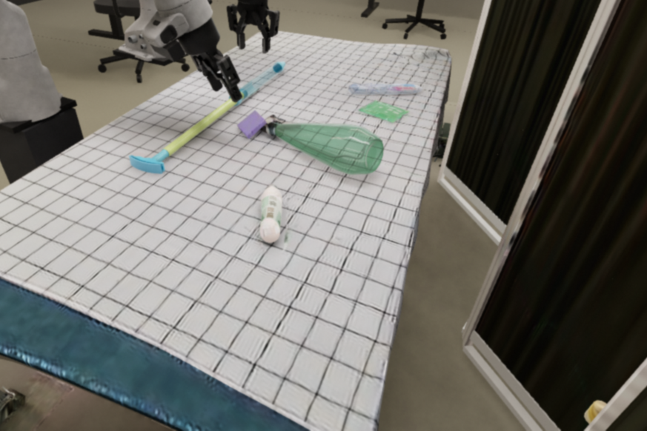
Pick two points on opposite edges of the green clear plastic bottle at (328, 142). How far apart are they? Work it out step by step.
True size ≈ 8.0 cm
Edges: (322, 162), (335, 123)
Apparent size = √((335 − 322)² + (162 − 123)²) = 41 px
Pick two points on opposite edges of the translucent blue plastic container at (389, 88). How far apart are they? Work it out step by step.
True size ≈ 20.9 cm
Edges: (348, 88), (422, 88)
Apparent size = 422 − 348 = 74 px
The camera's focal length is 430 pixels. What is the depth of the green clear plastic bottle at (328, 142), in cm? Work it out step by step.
Depth = focal length × true size / apparent size = 430 × 8.0 / 41 = 83.9 cm
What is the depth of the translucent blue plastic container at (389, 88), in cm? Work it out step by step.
Depth = focal length × true size / apparent size = 430 × 20.9 / 74 = 121.4 cm
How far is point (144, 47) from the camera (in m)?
1.323
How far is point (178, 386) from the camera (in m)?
0.486
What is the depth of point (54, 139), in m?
1.026
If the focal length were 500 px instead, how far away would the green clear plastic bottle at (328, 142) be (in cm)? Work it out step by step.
Depth = focal length × true size / apparent size = 500 × 8.0 / 41 = 97.6 cm
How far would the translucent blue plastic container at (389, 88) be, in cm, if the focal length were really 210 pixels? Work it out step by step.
Depth = focal length × true size / apparent size = 210 × 20.9 / 74 = 59.3 cm
